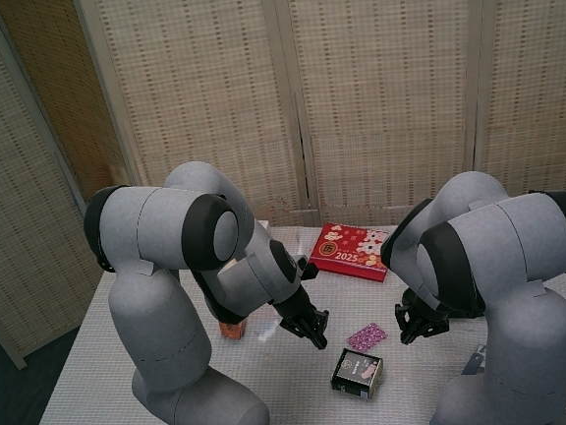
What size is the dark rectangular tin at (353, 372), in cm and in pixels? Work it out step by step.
Physical size ≈ 10.0 cm
Edges: (334, 367), (378, 380)
Apparent size = √((378 − 334)² + (380 − 367)²) = 46 px
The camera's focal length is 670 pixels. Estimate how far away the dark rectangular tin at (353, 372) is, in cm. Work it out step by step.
Distance from the camera = focal length × physical size ÷ apparent size = 670 × 10.0 ÷ 46 = 145.7 cm
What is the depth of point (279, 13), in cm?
172.0
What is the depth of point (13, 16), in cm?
192.2
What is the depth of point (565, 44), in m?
1.779
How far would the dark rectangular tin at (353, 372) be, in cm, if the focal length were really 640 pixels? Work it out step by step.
Distance from the camera = focal length × physical size ÷ apparent size = 640 × 10.0 ÷ 46 = 139.1 cm
